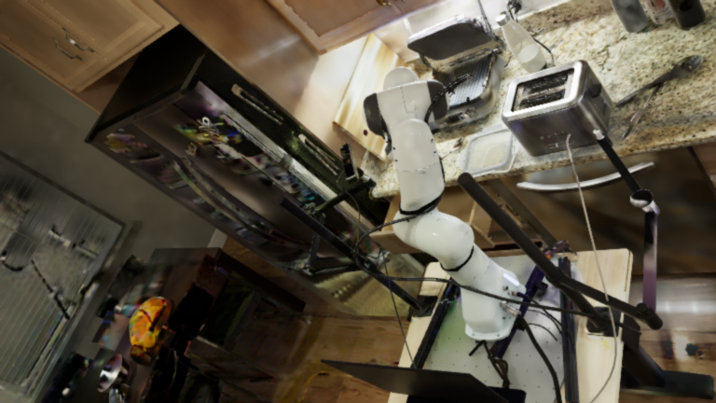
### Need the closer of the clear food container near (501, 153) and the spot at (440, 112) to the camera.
spot at (440, 112)

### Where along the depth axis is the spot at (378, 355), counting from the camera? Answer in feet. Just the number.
10.3

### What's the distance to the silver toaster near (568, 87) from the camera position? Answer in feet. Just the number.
5.5

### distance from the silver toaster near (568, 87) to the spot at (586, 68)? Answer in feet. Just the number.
0.2

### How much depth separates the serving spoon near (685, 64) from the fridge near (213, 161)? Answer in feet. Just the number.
1.8

